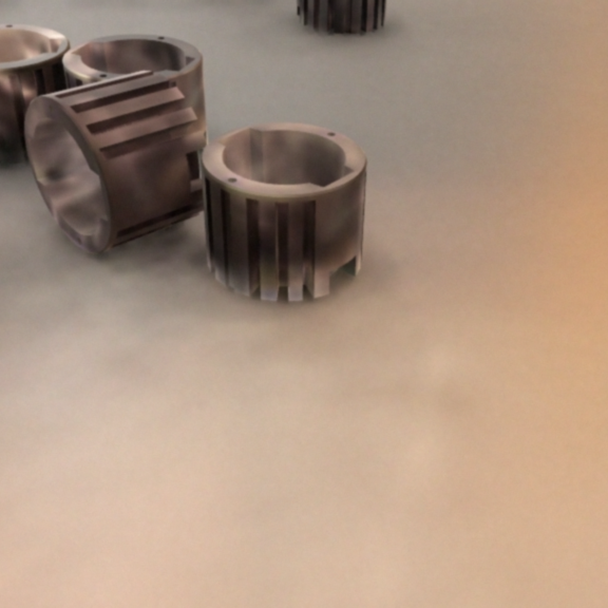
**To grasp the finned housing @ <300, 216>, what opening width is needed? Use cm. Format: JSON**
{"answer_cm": 4.9}

